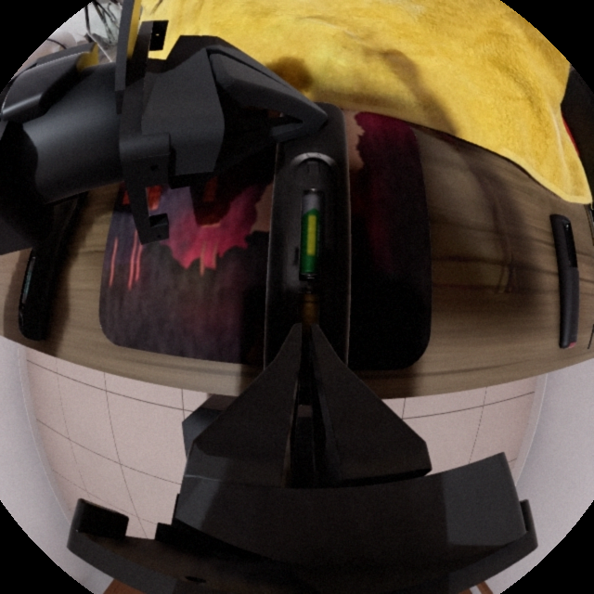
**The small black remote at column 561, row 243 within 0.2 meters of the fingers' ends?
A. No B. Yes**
A

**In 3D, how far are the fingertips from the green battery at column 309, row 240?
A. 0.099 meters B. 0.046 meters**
B

